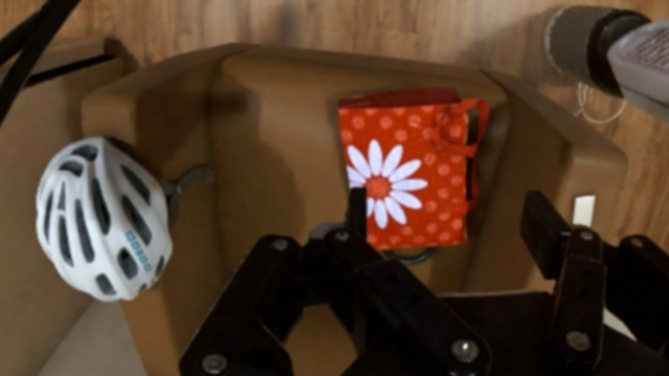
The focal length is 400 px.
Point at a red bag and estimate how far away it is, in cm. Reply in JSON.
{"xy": [385, 137], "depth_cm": 63.3}
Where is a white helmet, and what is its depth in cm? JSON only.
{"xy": [98, 256], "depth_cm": 39.1}
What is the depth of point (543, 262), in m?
0.139
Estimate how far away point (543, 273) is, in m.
0.138
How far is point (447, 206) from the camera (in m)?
0.689
